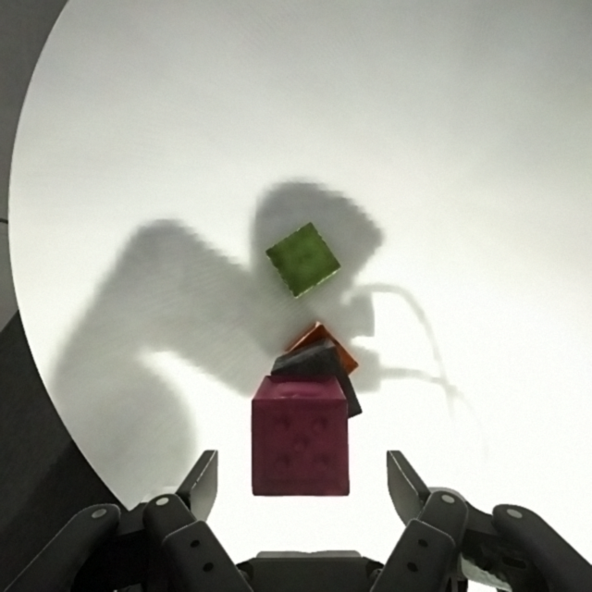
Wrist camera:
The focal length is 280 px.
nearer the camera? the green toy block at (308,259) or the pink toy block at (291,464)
pink toy block
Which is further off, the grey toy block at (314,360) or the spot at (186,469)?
spot at (186,469)
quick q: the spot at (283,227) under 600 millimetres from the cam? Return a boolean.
True
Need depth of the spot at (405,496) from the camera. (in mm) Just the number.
113
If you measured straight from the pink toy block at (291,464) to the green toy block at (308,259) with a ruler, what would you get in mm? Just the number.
173
